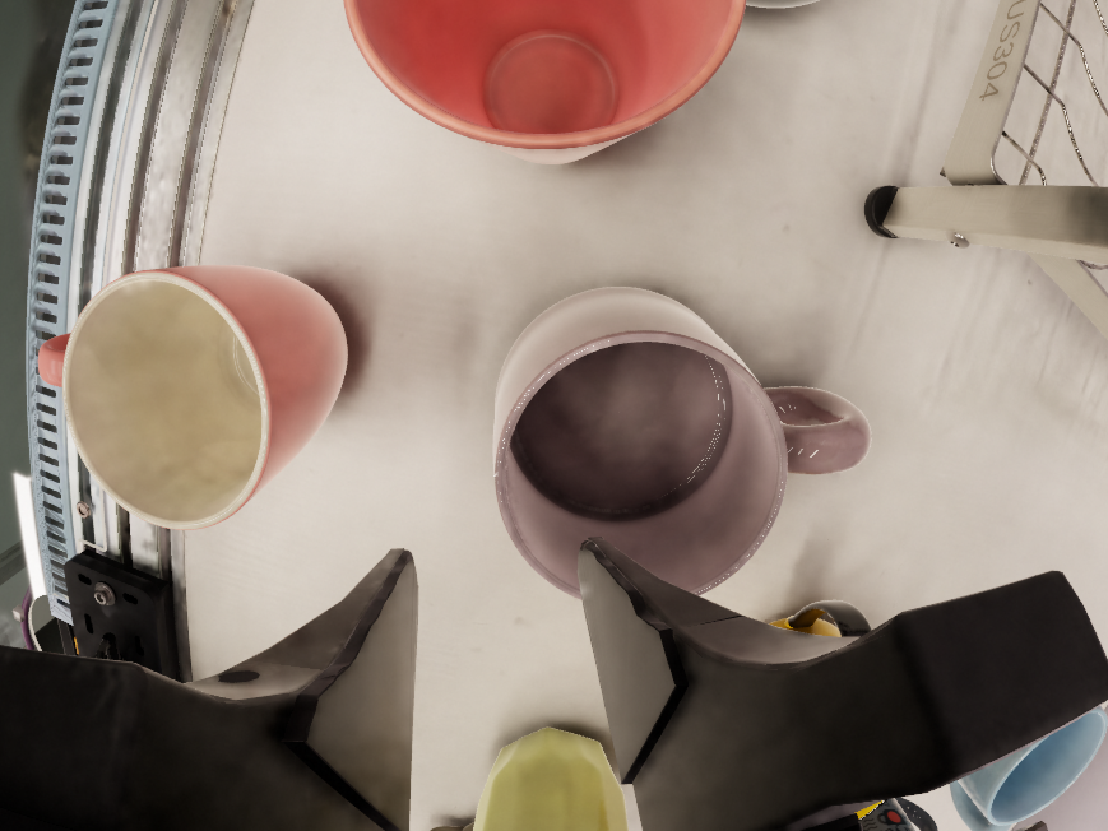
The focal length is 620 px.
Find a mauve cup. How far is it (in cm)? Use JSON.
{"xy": [588, 419], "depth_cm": 25.7}
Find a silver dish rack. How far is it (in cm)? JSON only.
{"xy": [1079, 230], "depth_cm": 10.9}
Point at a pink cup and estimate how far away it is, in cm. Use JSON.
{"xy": [207, 360], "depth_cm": 24.7}
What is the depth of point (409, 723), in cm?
11.9
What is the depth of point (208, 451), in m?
0.23
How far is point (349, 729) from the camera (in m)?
0.07
